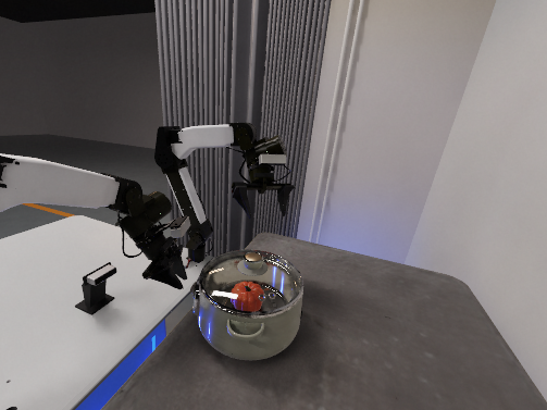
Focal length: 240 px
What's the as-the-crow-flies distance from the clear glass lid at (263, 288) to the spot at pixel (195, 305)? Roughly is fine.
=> 6 inches
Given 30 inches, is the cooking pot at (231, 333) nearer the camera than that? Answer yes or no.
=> yes
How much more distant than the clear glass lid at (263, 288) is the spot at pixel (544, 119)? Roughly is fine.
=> 9 inches
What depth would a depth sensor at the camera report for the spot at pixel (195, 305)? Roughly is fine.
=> 20 inches
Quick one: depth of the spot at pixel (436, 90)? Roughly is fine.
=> 53 inches
